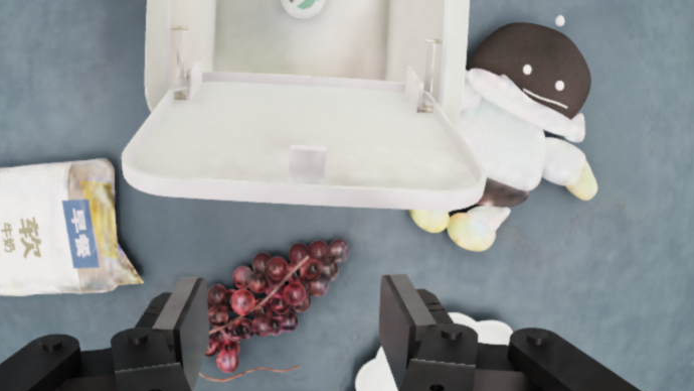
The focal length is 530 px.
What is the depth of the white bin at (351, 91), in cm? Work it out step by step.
Actual size: about 13.8 cm
Opposite edges: (146, 14), (467, 30)
Size in pixels = sqrt((467 - 146)^2 + (30 - 14)^2) = 321 px
Distance = focal length * actual size / size in pixels = 530 * 13.8 / 321 = 22.8 cm
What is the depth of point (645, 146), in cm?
39.1
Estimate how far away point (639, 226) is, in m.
0.405
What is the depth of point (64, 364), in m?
0.097
